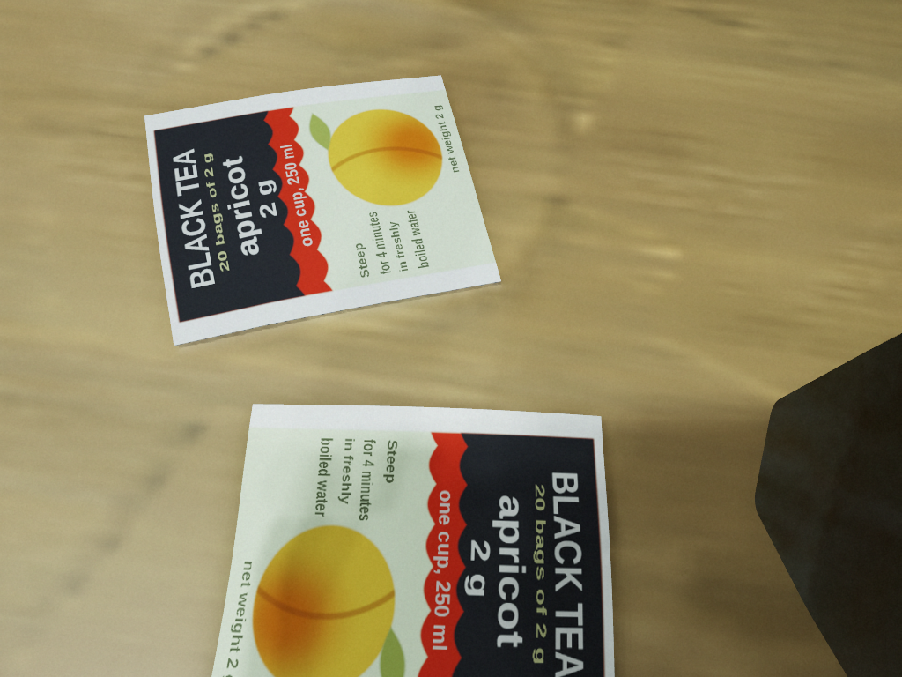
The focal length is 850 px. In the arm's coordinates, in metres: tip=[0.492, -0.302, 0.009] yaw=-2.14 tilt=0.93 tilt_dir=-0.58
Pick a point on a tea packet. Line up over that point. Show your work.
Tea packet: pixel (390, 173)
Going straight down, the gripper lands at: (396, 589)
Gap right in the image ≈ -0.004 m
Gap up in the image ≈ 0.086 m
Image right, in the arm's axes = (cos(yaw), sin(yaw)) = (cos(-2.14), sin(-2.14)) = (-0.539, -0.842)
Image up, in the arm's axes = (-sin(yaw), cos(yaw)) = (0.842, -0.539)
Move = gap right × image right + gap up × image up = -0.004 × (-0.539, -0.842) + 0.086 × (0.842, -0.539) = (0.075, -0.043) m
New position = tip + move = (0.492, -0.302) + (0.075, -0.043) = (0.567, -0.345) m
Length of the move = √(0.075² + (-0.043)²) = 0.086 m
Lined up before the move (within 0.02 m)? 0.086 ≥ 0.02, so no
